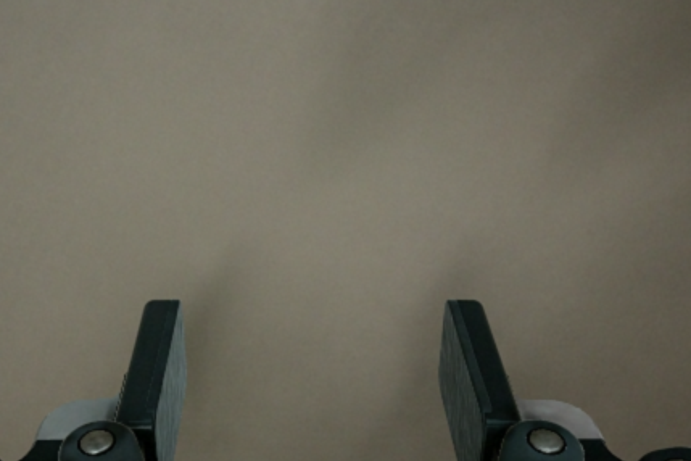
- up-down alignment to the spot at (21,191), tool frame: 10 millimeters up.
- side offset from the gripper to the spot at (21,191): 72 millimeters left.
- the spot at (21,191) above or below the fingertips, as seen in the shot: Above.
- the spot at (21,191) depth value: 214 millimeters.
